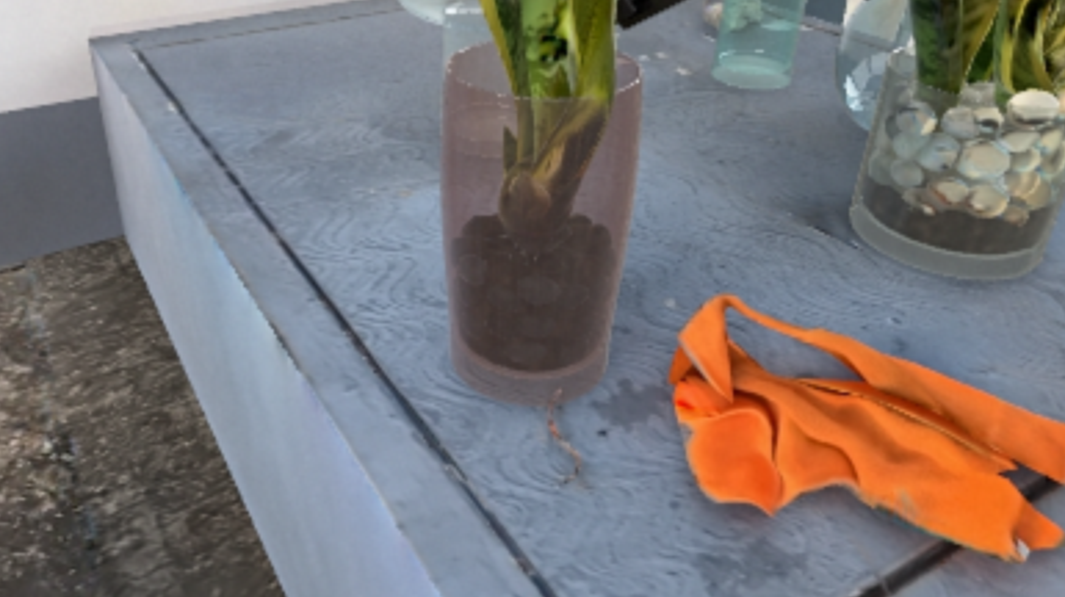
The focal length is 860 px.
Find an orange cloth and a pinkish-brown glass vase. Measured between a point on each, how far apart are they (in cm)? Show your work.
Orange cloth: pixel (925, 424), depth ≈ 46.4 cm
Pinkish-brown glass vase: pixel (540, 172), depth ≈ 42.6 cm
Offset in the image plane ≈ 25.3 cm
Depth offset = 46.4 − 42.6 = 3.8 cm
Distance = √(offset in the image plane² + depth offset²) = √(25.3² + 3.8²) = 25.6 cm
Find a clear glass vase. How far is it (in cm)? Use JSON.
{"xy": [983, 197], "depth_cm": 58.8}
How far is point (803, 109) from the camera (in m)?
0.905
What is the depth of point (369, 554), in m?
0.478
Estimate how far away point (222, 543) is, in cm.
78.6
